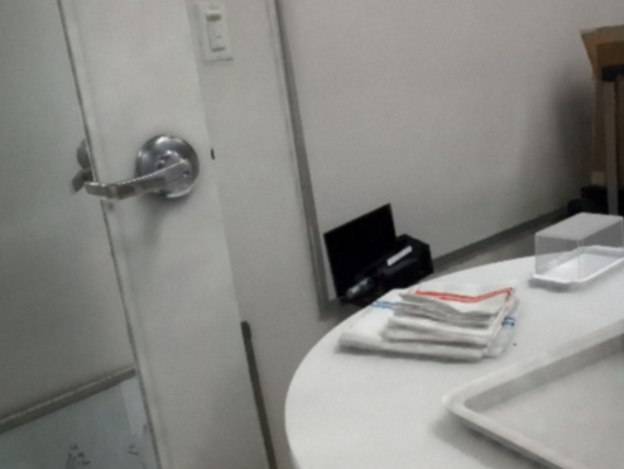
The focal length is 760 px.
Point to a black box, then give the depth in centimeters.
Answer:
(390, 278), 165.1 centimeters

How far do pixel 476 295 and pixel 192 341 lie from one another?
16.84 inches

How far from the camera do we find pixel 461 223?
1.932m

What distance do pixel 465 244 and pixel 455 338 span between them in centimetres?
102.9

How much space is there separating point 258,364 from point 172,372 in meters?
0.479

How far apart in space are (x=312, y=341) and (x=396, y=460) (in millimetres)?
950

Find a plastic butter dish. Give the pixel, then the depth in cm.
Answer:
(618, 264), 118.9 cm

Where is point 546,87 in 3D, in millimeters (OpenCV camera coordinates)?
(628, -392, 2077)

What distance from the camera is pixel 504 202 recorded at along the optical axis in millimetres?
2027

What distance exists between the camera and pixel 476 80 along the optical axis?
1.904m

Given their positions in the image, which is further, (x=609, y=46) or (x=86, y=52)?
(x=609, y=46)

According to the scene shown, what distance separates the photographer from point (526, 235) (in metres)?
2.121

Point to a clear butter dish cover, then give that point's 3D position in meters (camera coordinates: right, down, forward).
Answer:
[604, 243], at (0.441, 0.014, 1.160)

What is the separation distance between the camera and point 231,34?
1.479 m

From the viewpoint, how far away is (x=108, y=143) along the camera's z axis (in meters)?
1.044

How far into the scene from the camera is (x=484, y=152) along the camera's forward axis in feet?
6.409

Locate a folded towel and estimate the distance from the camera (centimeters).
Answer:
[459,302], 103.0 centimeters

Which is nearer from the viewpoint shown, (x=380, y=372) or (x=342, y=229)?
(x=380, y=372)

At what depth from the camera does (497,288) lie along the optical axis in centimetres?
104.3

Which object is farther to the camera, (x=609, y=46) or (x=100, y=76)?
(x=609, y=46)

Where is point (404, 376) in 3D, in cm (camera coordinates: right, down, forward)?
(11.3, 17.2, 92.5)
